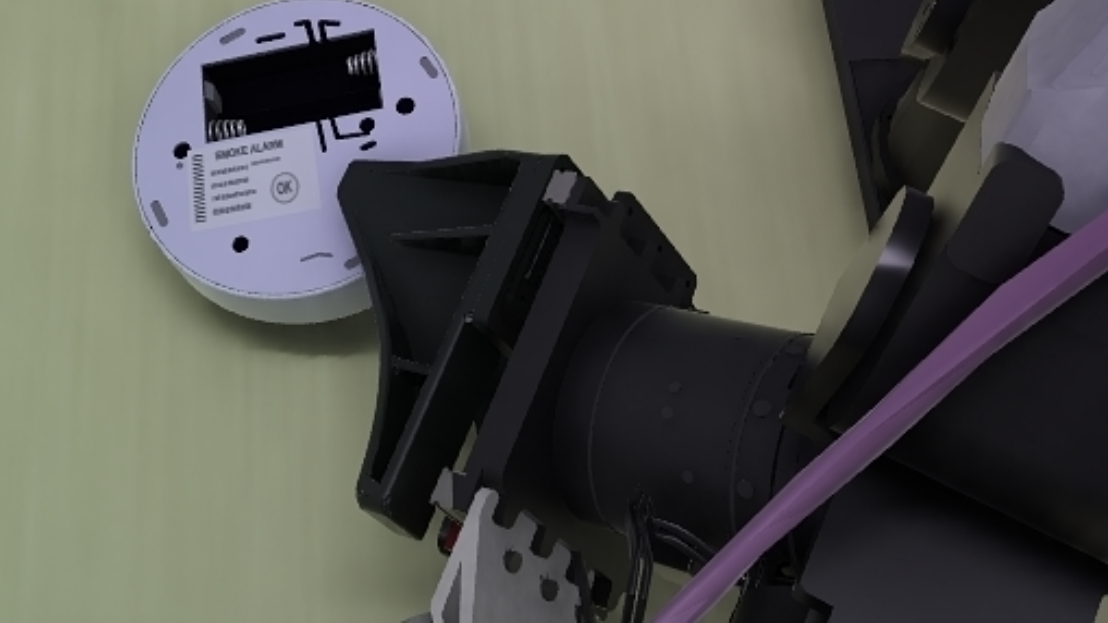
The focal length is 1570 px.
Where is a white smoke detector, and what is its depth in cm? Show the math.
Position in the image: (375, 86)
Opposite edges: (200, 293), (384, 9)
Span in pixels = √((384 − 200)² + (293 − 9)²) = 338 px
Real span ≈ 10.5 cm
Distance = focal length × real span / span in pixels = 1570 × 10.5 / 338 = 48.8 cm
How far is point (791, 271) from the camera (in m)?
0.512
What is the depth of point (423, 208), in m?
0.435
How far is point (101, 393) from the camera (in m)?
0.496
